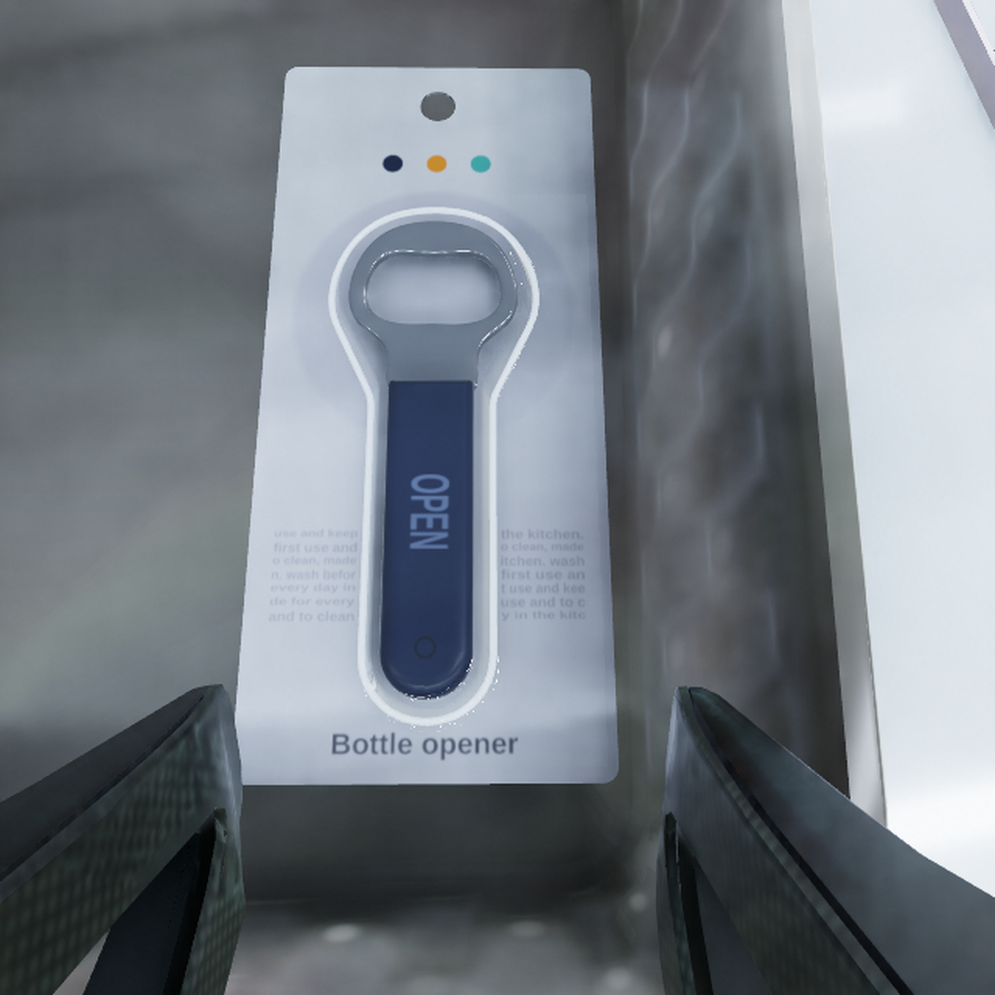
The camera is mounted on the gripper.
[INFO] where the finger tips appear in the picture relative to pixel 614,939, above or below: above
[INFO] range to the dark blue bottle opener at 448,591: 16.8cm
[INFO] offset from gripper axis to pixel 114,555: 7.1cm left / 2.7cm down
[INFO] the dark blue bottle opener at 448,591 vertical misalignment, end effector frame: 2.8cm down
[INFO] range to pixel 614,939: 13.9cm
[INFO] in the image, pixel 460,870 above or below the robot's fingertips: below
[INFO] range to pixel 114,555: 17.9cm
